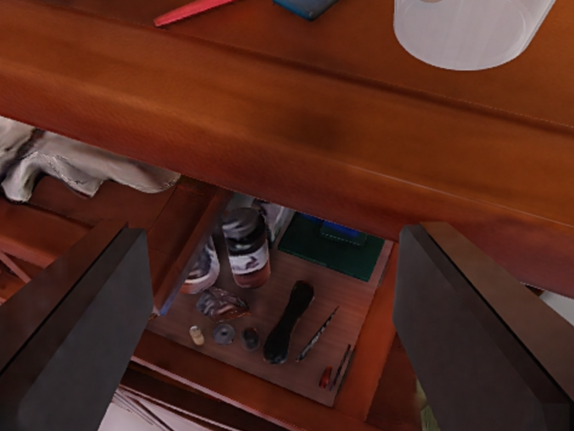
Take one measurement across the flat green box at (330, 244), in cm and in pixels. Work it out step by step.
Actual size ≈ 10.5 cm
Edge pixels: (286, 228), (376, 261)
Apparent size = √((376 − 286)² + (261 − 228)²) = 96 px
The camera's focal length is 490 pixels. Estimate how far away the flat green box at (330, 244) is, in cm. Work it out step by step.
Depth = focal length × actual size ÷ apparent size = 490 × 10.5 ÷ 96 = 53.6 cm
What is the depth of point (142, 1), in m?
0.17
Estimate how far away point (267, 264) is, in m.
0.50
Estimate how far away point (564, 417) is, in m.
0.04
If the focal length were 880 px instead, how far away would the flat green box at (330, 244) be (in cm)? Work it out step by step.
Depth = focal length × actual size ÷ apparent size = 880 × 10.5 ÷ 96 = 96.2 cm
